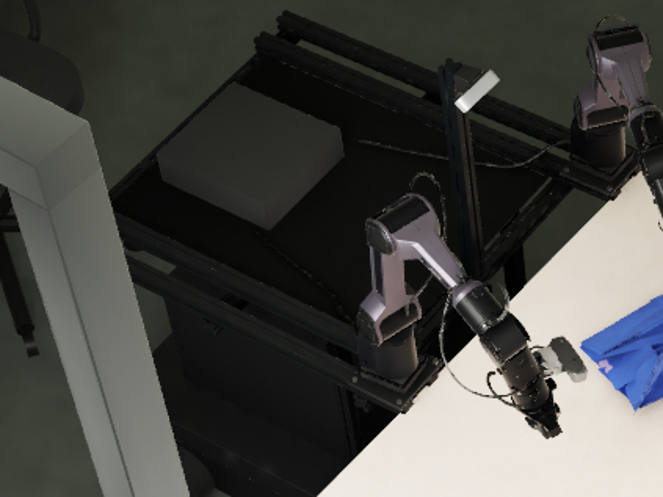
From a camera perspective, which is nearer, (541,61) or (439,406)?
(439,406)

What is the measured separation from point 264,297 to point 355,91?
1.863 feet

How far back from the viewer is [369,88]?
4684 millimetres

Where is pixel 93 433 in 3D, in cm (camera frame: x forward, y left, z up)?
(227.8, 22.1, -17.1)

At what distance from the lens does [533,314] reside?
4.256 m

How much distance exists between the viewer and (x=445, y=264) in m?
3.751

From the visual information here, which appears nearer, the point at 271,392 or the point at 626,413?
the point at 626,413

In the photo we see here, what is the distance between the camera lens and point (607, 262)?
432.0cm

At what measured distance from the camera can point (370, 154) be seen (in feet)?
15.065

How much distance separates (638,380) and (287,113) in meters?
0.923

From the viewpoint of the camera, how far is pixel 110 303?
2.158 metres

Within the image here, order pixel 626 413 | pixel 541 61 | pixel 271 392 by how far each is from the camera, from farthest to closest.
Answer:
pixel 541 61, pixel 271 392, pixel 626 413

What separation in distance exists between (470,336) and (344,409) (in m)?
0.420

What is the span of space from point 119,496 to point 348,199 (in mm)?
2219

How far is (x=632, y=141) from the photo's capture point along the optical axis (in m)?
5.602

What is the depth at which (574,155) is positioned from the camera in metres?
4.442

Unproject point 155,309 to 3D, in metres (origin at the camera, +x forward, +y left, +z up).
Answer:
(5.420, 0.386, -0.135)
